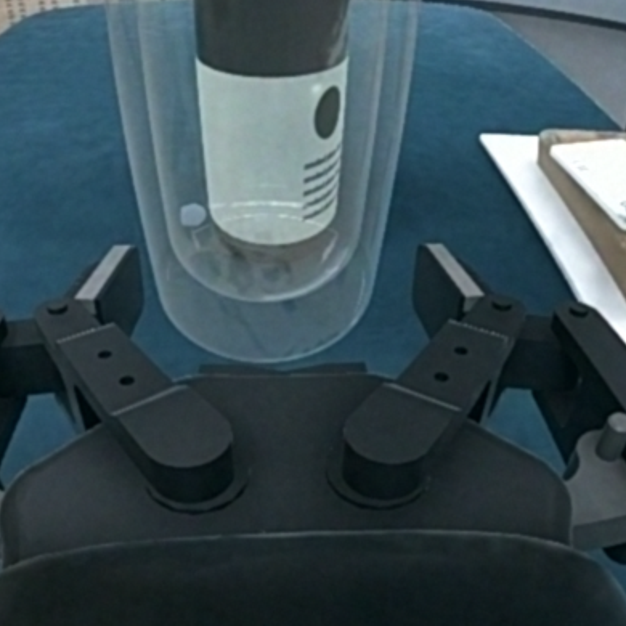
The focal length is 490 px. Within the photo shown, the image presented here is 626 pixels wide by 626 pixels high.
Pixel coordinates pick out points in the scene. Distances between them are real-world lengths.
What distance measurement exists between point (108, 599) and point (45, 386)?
9.0cm

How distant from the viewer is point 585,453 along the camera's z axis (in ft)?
0.251

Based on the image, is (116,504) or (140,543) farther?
(116,504)

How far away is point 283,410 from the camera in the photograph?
0.262 feet

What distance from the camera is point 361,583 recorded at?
2.7 centimetres

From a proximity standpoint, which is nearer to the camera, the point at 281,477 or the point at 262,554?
the point at 262,554

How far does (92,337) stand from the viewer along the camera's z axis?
84 millimetres

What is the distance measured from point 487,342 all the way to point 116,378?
6.4 centimetres

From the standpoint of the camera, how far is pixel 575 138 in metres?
0.280

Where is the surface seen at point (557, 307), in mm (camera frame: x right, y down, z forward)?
(58, 1, 107)

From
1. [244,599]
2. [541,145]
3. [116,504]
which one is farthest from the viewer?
[541,145]

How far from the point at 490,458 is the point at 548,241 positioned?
8.80 inches

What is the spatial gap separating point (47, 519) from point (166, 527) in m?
0.016

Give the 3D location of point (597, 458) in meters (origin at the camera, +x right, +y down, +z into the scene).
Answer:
(0.049, 0.028, 0.075)

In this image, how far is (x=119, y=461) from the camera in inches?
2.63

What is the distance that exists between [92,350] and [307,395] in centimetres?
3.8

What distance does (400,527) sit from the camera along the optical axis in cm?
6.0

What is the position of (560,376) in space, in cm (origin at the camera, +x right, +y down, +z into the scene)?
(5.8, 1.8, 10.7)

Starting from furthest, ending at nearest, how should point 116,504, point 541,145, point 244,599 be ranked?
point 541,145 > point 116,504 > point 244,599

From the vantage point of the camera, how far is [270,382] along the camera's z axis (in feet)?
0.282

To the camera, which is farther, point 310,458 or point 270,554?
point 310,458

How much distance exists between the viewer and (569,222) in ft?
0.875

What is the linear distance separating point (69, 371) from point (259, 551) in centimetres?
6.4
